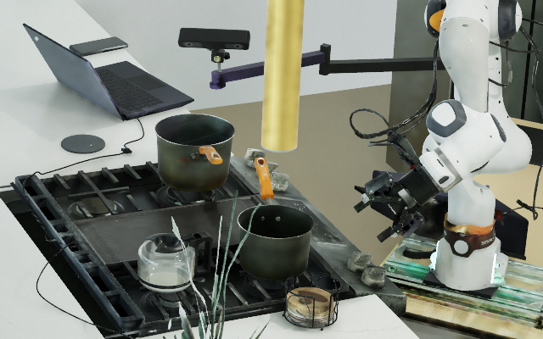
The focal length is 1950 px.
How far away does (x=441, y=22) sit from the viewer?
4312 mm

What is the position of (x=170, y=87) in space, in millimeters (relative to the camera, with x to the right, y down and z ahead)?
(-273, -220, 5259)

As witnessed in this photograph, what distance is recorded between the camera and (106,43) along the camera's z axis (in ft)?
18.217

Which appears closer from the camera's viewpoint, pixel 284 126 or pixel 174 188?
pixel 284 126

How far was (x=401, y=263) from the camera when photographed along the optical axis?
4.779 m

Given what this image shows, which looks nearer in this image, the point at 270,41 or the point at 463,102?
the point at 270,41

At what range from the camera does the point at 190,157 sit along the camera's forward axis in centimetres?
458.8

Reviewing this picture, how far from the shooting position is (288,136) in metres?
3.297

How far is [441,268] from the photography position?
15.347 feet

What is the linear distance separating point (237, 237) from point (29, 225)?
542 mm

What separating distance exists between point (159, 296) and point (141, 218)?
306 millimetres

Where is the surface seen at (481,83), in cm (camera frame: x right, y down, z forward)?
(45.9, -18.8, 426.8)

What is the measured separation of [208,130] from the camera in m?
4.748

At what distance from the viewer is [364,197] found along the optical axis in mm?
4073

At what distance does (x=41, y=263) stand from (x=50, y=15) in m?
1.577

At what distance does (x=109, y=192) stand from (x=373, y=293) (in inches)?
28.81

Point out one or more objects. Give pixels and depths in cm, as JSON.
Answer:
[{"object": "dark grey disc", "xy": [81, 145], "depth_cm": 491.7}, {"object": "open laptop", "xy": [129, 85], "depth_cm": 526.2}, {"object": "thin black power cable", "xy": [125, 149], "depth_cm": 489.3}, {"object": "potted green plant", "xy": [202, 320], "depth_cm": 332.9}, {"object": "large dark pot", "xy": [196, 167], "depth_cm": 460.4}, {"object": "cast iron grate", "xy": [237, 295], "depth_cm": 418.6}]

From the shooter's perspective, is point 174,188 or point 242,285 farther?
point 174,188
